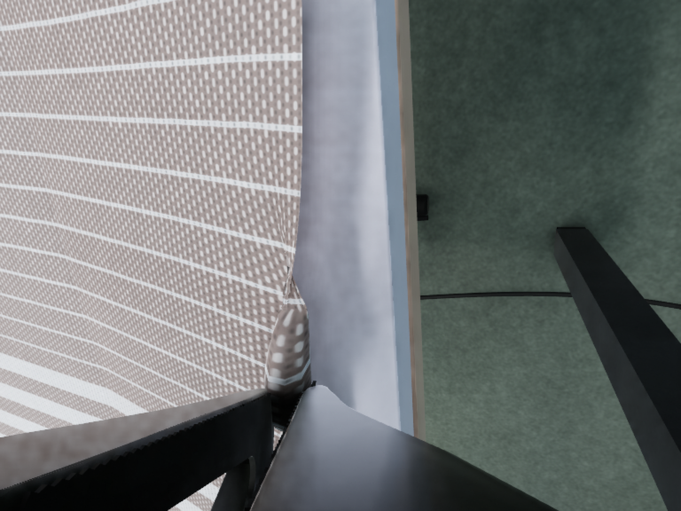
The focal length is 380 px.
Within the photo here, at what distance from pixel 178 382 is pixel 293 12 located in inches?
4.83

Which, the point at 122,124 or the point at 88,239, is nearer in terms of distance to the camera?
the point at 122,124

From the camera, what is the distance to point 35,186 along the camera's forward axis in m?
0.14

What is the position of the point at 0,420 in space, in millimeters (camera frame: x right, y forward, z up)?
(-200, 222, -97)

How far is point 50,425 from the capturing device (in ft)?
0.66

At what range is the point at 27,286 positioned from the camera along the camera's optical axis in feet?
0.53

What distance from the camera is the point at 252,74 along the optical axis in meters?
0.08

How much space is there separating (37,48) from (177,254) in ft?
0.24

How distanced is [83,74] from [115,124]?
0.054 ft

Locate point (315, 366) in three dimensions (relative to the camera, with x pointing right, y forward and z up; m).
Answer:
(-0.008, 0.126, -0.037)

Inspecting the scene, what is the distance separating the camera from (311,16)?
0.288 ft

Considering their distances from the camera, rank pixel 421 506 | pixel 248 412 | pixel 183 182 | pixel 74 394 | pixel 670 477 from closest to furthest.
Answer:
pixel 421 506 < pixel 248 412 < pixel 183 182 < pixel 74 394 < pixel 670 477

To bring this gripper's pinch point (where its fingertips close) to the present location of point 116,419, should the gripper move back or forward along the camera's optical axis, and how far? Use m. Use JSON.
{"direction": "back", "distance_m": 0.044}

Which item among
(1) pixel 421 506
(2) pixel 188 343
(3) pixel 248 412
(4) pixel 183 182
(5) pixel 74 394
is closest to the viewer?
(1) pixel 421 506

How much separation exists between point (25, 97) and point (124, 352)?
95 millimetres

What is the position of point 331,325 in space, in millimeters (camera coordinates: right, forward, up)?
(-3, 117, -22)

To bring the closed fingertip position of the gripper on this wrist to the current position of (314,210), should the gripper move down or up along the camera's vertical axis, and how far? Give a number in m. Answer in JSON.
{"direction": "up", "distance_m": 0.050}

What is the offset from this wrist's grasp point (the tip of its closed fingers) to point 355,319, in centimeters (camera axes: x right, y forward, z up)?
(1.6, 2.3, 1.9)

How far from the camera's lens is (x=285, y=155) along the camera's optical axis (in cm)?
8.0

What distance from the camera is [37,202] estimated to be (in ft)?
0.46

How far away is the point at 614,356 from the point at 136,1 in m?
0.46

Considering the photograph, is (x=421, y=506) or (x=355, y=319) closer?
(x=421, y=506)

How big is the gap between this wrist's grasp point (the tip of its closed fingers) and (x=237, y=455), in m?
0.03

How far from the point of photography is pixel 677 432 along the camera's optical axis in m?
0.27

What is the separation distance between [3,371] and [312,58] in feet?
0.75

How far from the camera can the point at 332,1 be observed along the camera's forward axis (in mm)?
85

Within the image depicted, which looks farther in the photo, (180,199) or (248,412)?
(180,199)
